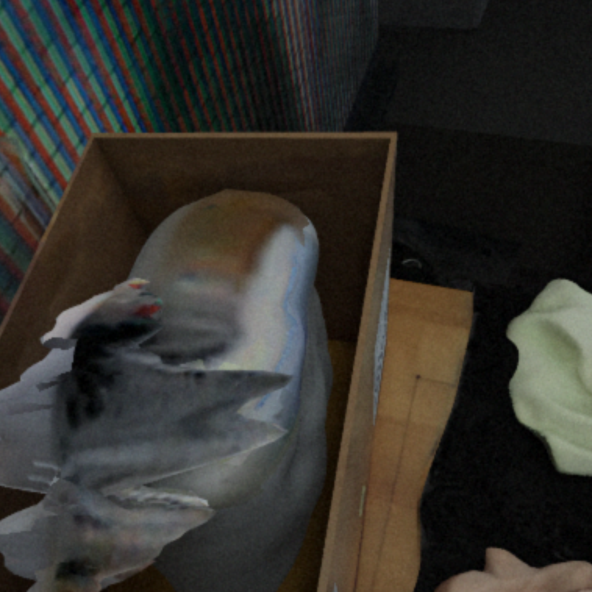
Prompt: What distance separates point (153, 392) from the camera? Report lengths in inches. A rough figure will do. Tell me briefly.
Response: Point (153, 392) is at a depth of 12 inches.

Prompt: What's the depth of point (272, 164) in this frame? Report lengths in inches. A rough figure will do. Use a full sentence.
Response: Seen from the camera, point (272, 164) lies at a depth of 19 inches.

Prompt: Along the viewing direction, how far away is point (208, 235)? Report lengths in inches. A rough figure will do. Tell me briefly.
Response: Point (208, 235) lies at roughly 16 inches from the camera.

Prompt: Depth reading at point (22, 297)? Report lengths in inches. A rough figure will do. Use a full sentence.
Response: The distance from the camera to point (22, 297) comes out to 16 inches.

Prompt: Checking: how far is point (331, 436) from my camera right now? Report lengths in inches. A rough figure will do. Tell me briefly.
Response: The photo places point (331, 436) at a depth of 25 inches.

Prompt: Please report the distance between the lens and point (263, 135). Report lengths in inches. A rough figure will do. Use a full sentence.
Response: The distance from the camera to point (263, 135) comes out to 19 inches.

